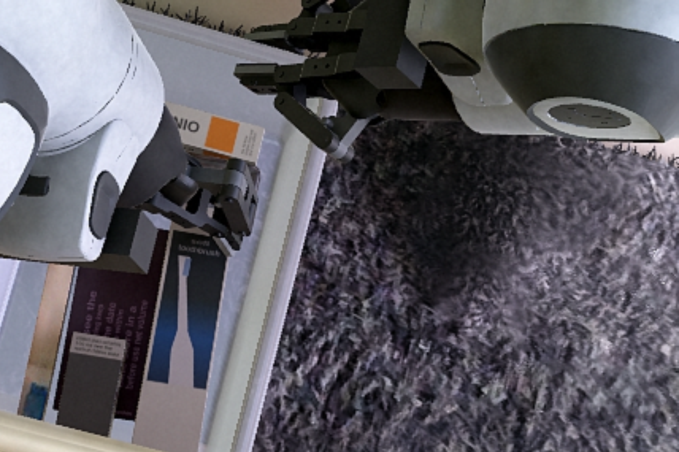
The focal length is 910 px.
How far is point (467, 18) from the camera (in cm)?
42.3
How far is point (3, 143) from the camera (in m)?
0.359
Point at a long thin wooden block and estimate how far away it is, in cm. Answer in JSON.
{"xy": [46, 337], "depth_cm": 64.5}
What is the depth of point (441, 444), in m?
0.763
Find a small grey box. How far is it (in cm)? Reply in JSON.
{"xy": [92, 373], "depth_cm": 62.0}
